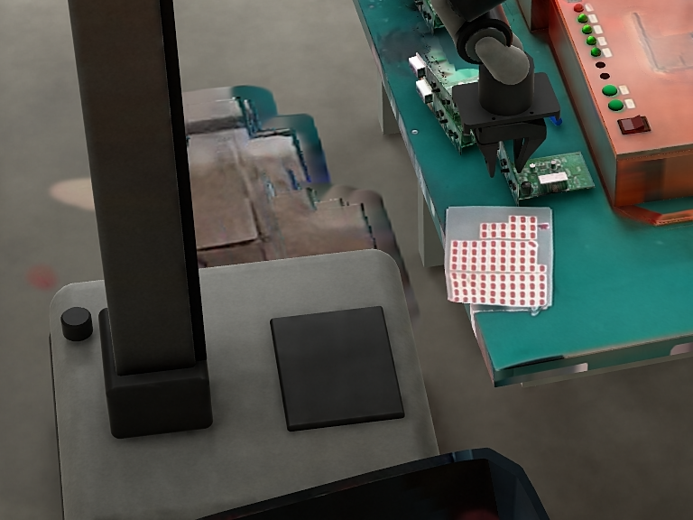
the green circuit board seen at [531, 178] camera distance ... 2.74 metres.
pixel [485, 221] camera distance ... 2.71 metres.
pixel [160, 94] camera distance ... 2.91 metres.
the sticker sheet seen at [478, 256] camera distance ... 2.67 metres.
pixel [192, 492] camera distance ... 3.18 metres.
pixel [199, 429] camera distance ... 3.25 metres.
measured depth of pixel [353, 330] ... 3.36 metres.
